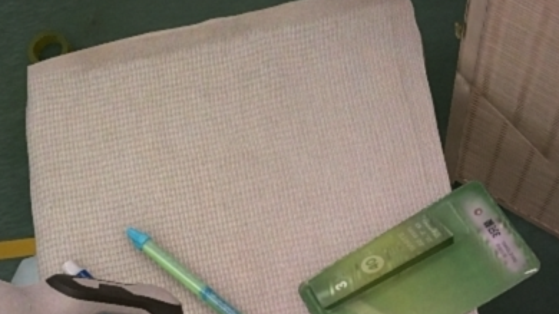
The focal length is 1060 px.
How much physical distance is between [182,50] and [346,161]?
378 mm

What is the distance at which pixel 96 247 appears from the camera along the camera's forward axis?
1873 mm

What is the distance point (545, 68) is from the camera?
5.826ft

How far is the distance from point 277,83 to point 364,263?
1.264ft

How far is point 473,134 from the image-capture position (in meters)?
2.223

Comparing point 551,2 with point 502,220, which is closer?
point 551,2

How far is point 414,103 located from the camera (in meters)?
1.898

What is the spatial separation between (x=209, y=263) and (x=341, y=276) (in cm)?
24.0

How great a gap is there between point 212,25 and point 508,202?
884mm

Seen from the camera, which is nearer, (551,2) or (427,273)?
(551,2)

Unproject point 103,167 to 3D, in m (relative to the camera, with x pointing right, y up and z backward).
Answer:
(-0.320, -0.018, -1.923)

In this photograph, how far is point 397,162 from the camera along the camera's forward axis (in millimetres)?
1865

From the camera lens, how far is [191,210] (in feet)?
6.158

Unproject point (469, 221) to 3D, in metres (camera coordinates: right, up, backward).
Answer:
(0.322, -0.110, -1.813)

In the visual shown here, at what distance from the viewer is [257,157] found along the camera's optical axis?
1897mm

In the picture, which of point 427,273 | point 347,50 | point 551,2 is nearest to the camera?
point 551,2

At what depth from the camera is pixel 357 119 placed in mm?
1900
